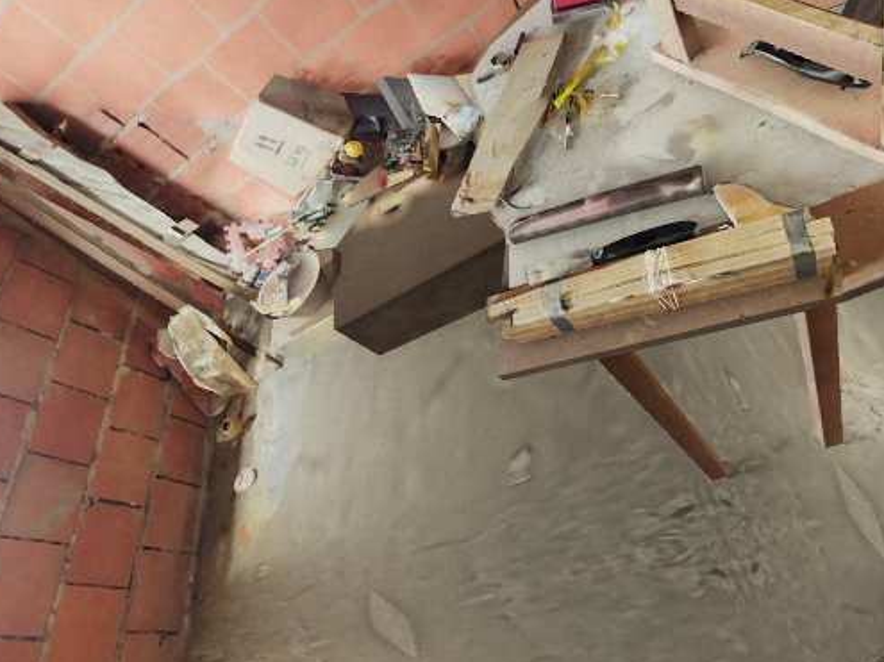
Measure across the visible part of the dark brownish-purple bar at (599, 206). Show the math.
Actual size ~ 23.6 cm
Edges: (507, 232), (705, 178)
Size in the image = sqrt((705 - 507)**2 + (232 - 178)**2) = 205 px
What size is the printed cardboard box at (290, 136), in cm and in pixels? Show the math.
Actual size ~ 37.0 cm
Edges: (266, 181), (318, 87)
Size in the image = sqrt((318 - 266)**2 + (181 - 87)**2) = 107 px
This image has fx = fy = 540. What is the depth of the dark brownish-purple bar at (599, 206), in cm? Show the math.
Depth = focal length * actual size / size in the image = 540 * 23.6 / 205 = 62.2 cm
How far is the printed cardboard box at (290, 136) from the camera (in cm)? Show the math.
Depth = focal length * actual size / size in the image = 540 * 37.0 / 107 = 186.7 cm
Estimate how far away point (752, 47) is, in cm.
61.5
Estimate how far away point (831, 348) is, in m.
0.755
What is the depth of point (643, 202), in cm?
61.1
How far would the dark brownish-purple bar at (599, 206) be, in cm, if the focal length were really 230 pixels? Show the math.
Depth = focal length * actual size / size in the image = 230 * 23.6 / 205 = 26.5 cm
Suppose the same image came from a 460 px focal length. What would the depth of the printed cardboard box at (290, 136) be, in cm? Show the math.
Depth = focal length * actual size / size in the image = 460 * 37.0 / 107 = 159.1 cm
